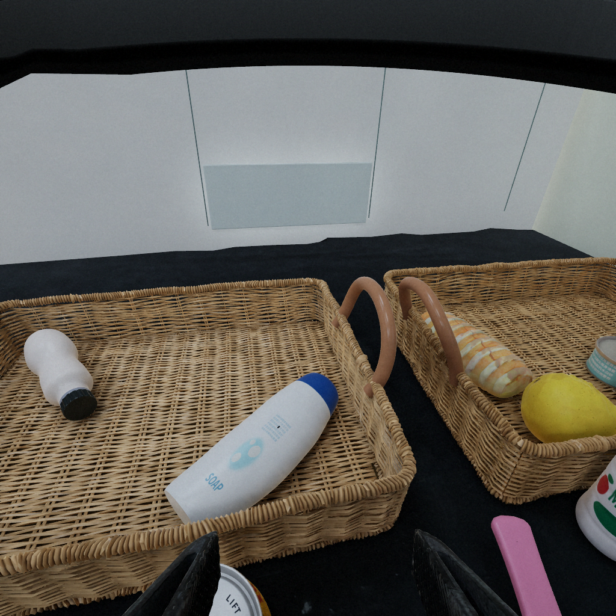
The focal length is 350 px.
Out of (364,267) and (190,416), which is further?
(364,267)

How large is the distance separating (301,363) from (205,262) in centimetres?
34.0

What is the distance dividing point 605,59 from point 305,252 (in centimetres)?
68.4

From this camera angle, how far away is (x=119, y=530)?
0.246m

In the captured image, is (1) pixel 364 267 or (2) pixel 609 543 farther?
(1) pixel 364 267

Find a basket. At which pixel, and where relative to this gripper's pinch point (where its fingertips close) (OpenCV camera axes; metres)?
(165,401), offset (-0.146, 0.021, 0.245)

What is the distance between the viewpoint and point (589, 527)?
9.69 inches

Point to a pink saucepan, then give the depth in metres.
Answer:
[509,528], 0.201 metres

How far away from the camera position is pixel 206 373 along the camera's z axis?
15.01 inches

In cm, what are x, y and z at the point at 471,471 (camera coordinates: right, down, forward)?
(14.1, 14.0, 29.7)

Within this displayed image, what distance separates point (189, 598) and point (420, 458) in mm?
271

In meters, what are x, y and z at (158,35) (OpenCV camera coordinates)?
(-0.006, -0.011, 0.015)

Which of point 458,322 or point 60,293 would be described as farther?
point 60,293

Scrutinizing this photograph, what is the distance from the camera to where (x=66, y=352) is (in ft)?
1.162

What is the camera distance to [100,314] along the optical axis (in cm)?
41.3

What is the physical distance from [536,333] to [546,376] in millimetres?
190

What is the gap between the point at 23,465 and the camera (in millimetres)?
291

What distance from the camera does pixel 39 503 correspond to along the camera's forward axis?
0.856ft

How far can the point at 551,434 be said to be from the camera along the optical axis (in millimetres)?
279

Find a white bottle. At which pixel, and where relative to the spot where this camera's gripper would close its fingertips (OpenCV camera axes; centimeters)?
(208,480), offset (-7.1, 4.6, 13.5)
